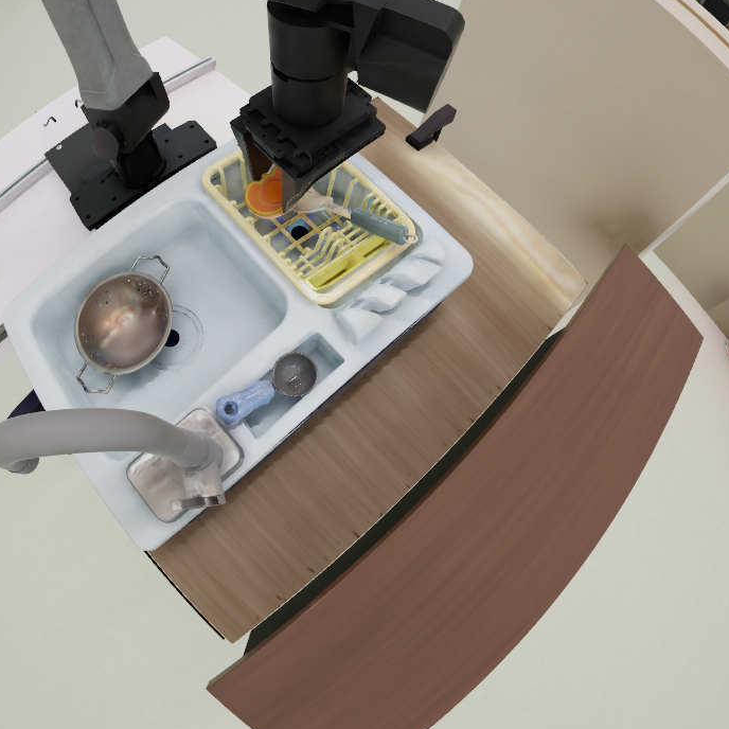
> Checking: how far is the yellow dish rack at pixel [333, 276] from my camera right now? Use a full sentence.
From the viewpoint of this photo, the yellow dish rack at pixel [333, 276] is 40.4 cm away.
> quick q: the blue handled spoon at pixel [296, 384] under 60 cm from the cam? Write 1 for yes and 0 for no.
1
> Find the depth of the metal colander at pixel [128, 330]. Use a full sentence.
Looking through the camera, the metal colander at pixel [128, 330] is about 37.5 cm away.
